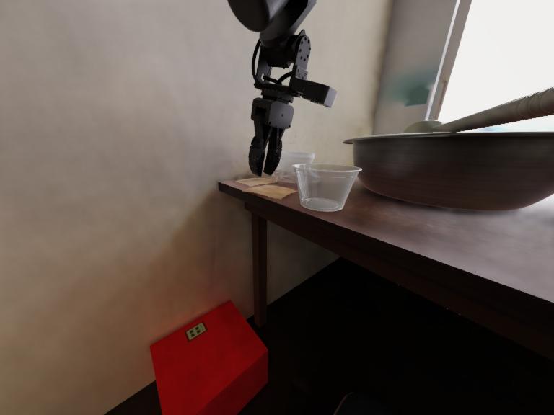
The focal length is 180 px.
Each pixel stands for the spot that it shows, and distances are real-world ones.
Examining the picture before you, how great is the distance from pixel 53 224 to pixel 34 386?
1.464ft

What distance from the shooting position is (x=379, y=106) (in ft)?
4.093

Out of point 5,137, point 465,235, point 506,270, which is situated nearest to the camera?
point 506,270

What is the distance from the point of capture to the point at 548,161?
29.4 centimetres

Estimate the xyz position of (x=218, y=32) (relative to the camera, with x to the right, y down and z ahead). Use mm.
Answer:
(-176, -533, 539)

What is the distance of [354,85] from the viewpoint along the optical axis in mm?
1035

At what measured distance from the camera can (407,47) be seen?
1.075 m

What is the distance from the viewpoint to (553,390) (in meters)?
0.675

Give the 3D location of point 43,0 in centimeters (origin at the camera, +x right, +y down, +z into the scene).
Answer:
(-44.9, -39.9, 34.2)

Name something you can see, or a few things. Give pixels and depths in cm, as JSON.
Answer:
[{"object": "clear plastic container", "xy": [320, 196], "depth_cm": 35.3}, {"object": "red box", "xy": [185, 375], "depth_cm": 54.4}, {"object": "tan sheet", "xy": [278, 191], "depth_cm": 51.6}]

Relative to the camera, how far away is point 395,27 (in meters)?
1.098

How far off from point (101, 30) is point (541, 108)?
2.363 feet

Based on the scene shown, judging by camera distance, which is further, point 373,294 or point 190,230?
point 373,294

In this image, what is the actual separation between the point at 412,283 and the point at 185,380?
68.0cm

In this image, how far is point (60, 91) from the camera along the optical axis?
1.247 feet

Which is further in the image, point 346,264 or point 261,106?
point 346,264

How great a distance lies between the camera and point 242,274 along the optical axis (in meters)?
0.835

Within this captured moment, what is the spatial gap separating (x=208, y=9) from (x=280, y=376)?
1.268m
